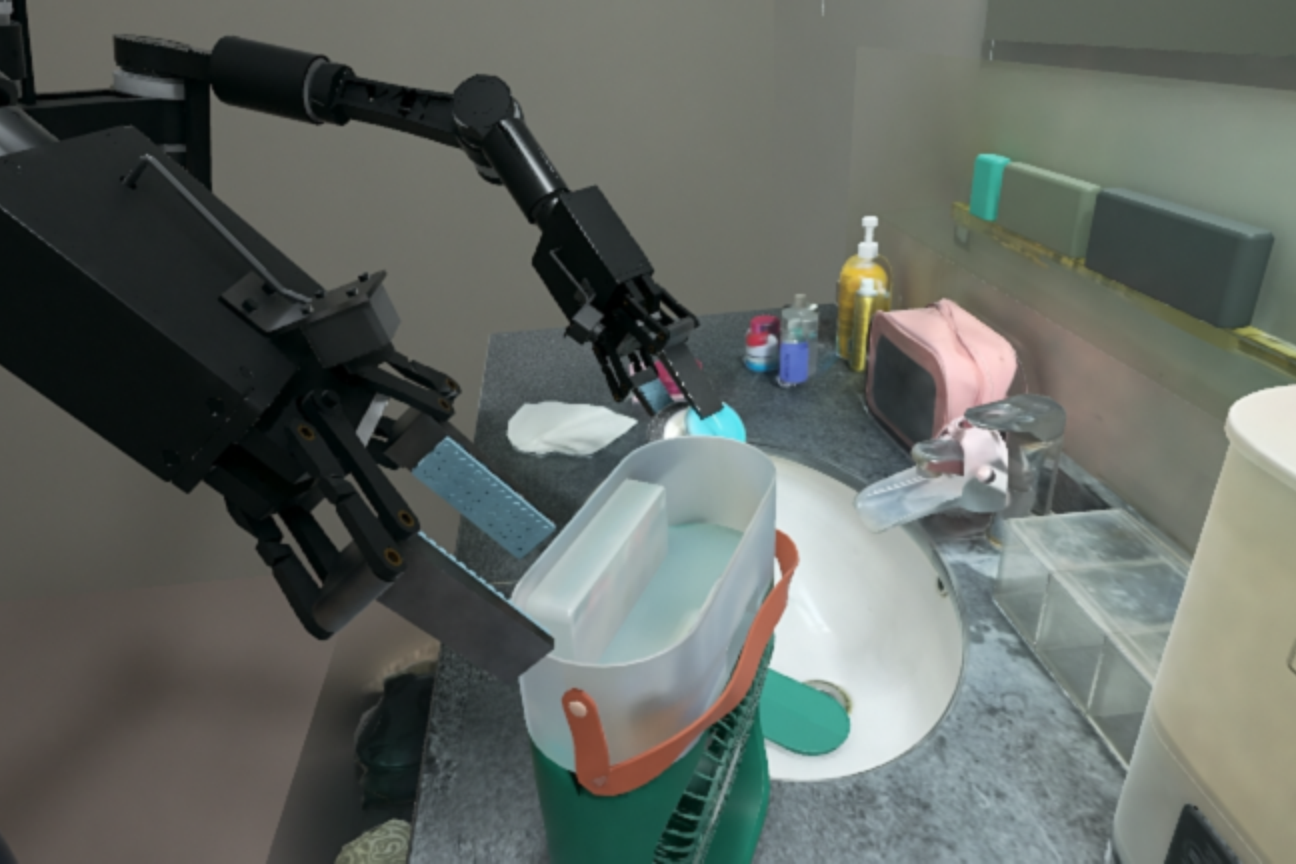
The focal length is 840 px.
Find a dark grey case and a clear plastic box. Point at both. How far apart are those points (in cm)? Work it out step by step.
Dark grey case: pixel (1141, 227), depth ≈ 66.1 cm
Clear plastic box: pixel (1109, 579), depth ≈ 62.0 cm
Difference across the image ≈ 27.4 cm
Depth difference = 66.1 − 62.0 = 4.1 cm
Straight-line distance = √(difference across the image² + depth difference²) = √(27.4² + 4.1²) = 27.7 cm
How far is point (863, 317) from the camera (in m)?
1.147
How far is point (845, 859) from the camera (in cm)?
52.5
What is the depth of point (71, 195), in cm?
23.5
